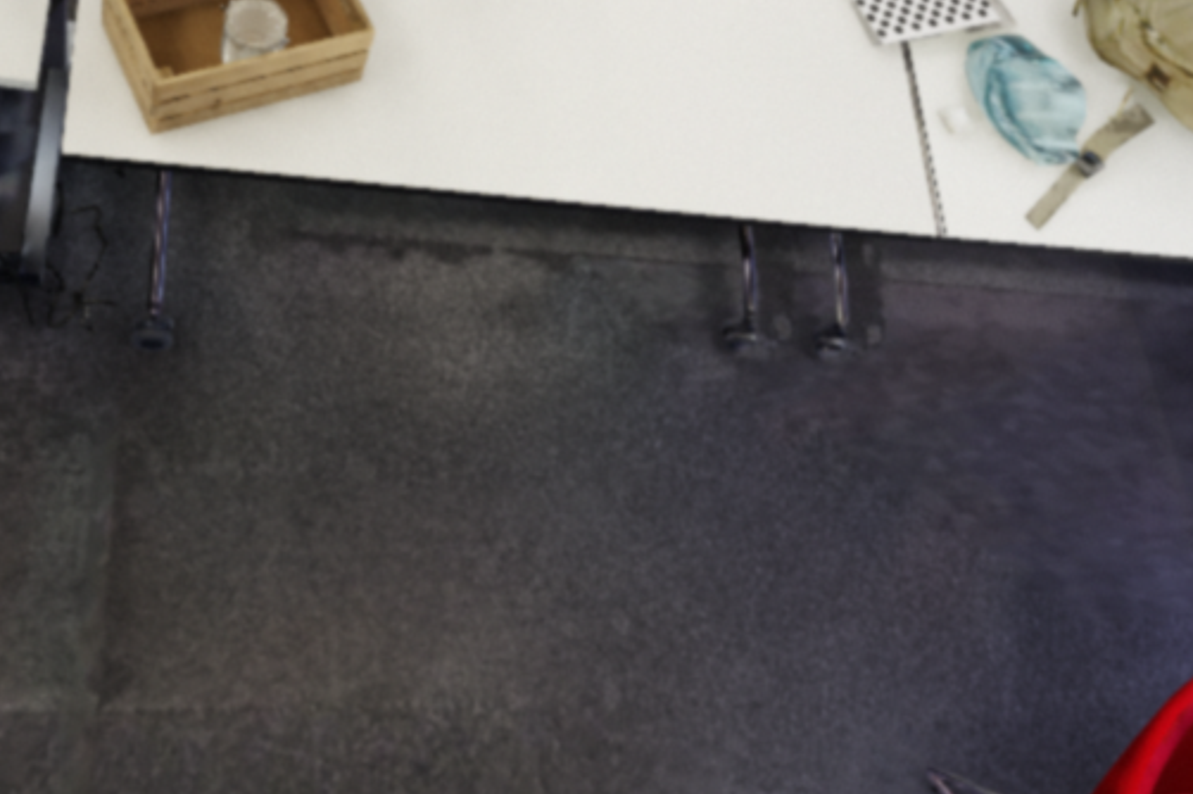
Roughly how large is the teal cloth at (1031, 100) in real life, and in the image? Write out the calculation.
True span ≈ 28.3 cm
Edge pixels: (969, 47), (1076, 139)
Apparent span = √((1076 - 969)² + (139 - 47)²) = 141 px
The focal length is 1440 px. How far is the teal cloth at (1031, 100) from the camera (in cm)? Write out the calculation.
Distance = focal length × true span / apparent span = 1440 × 28.3 / 141 = 289.0 cm
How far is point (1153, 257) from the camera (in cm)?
277.1
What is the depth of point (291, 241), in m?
3.033
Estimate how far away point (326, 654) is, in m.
2.669
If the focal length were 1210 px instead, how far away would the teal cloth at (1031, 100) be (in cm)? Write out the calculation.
Distance = focal length × true span / apparent span = 1210 × 28.3 / 141 = 242.9 cm
